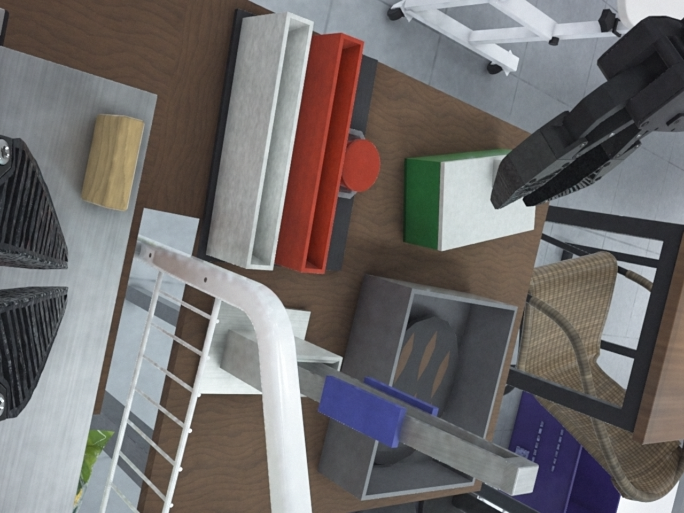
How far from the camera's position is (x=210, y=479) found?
0.526m

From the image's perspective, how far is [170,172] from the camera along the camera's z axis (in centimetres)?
45.8

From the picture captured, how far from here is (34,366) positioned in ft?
0.542

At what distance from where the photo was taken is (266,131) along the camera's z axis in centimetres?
43.7

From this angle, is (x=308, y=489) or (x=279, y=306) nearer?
(x=308, y=489)

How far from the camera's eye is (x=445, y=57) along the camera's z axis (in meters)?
1.911

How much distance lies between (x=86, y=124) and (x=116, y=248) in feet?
0.145

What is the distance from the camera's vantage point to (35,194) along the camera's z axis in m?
0.166

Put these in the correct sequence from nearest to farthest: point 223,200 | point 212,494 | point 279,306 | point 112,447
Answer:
point 279,306
point 223,200
point 212,494
point 112,447

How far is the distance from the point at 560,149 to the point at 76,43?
316 millimetres

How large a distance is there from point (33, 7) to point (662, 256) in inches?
38.78

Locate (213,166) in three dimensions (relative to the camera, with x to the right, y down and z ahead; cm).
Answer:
(-9.0, -6.2, 47.3)

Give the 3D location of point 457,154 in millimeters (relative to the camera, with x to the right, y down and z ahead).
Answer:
(108, -95, 632)

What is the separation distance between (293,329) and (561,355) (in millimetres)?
1507

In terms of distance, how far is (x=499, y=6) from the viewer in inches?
59.15

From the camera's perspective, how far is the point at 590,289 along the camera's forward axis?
74.20 inches

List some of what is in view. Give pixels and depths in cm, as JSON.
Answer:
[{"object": "holder", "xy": [289, 161], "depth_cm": 45.1}, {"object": "snack rack", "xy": [286, 383], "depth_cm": 34.0}]

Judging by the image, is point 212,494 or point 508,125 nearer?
point 212,494
